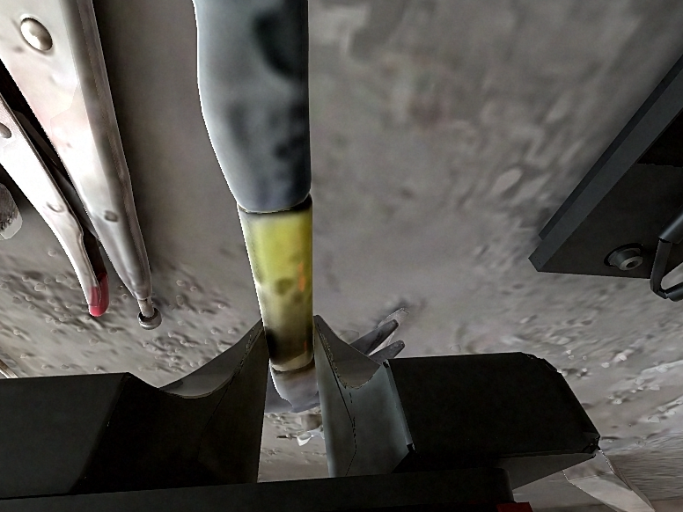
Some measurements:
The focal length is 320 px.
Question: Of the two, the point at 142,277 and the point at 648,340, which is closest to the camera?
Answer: the point at 142,277

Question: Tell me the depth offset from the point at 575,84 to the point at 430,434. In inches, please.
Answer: approx. -4.0 inches

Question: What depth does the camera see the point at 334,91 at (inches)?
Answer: approx. 4.9 inches

